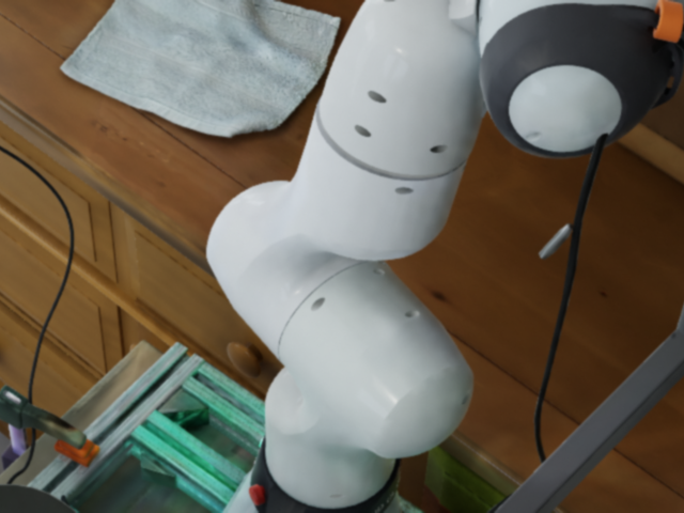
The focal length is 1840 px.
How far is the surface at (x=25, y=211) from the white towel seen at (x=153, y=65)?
0.31 metres.
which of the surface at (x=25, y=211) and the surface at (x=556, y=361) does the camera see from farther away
The surface at (x=25, y=211).
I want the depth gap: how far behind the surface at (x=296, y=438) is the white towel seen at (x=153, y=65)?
0.46 metres.
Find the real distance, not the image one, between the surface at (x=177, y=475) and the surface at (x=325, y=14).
0.54 metres.
